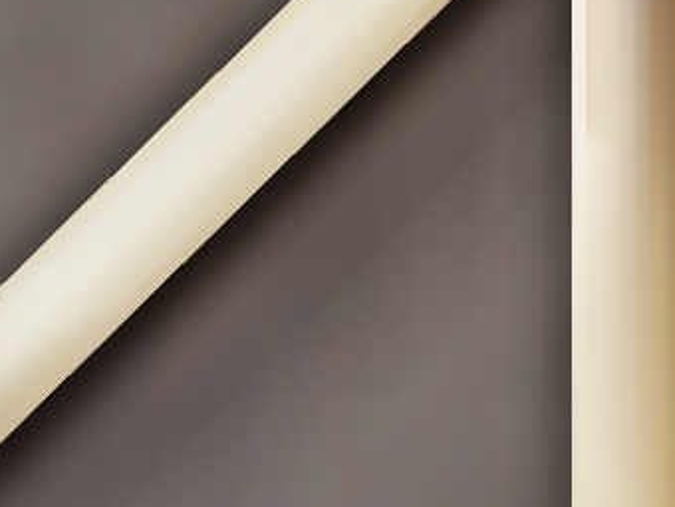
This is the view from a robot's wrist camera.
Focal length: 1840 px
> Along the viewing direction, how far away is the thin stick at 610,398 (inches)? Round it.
5 inches
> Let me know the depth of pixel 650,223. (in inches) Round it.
5 inches
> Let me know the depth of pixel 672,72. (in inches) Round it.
5 inches
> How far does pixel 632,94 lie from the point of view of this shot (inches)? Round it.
5 inches
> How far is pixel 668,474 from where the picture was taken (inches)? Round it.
5 inches
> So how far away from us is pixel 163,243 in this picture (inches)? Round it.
5 inches
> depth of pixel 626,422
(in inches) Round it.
5 inches
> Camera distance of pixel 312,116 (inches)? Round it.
5 inches
